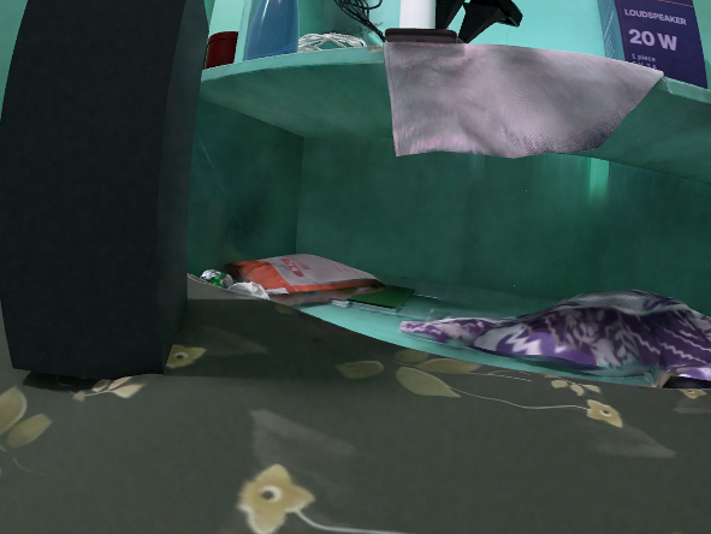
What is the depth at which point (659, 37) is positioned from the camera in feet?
1.378

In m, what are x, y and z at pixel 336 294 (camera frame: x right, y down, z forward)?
(-0.031, 0.044, 0.598)

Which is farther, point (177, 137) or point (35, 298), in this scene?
point (177, 137)

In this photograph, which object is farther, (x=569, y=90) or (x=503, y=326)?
(x=503, y=326)

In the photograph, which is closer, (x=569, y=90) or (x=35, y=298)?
(x=35, y=298)

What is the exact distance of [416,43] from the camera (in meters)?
0.335

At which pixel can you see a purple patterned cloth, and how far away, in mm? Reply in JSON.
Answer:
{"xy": [582, 339], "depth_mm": 367}

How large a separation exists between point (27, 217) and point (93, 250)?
6.2 cm

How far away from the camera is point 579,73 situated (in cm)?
28.0

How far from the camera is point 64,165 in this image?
0.187 metres

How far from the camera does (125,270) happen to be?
0.705 feet

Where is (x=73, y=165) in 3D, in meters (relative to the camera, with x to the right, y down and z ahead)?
(-0.190, -0.068, 0.190)

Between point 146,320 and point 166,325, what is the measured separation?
3.0 centimetres

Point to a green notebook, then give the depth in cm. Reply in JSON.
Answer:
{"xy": [398, 297], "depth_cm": 62.7}

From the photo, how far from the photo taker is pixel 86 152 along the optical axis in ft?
0.626

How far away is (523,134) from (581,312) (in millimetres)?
235

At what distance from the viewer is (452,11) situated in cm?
33.5

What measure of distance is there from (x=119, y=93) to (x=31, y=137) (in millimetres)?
75

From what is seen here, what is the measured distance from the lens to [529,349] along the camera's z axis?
15.34 inches
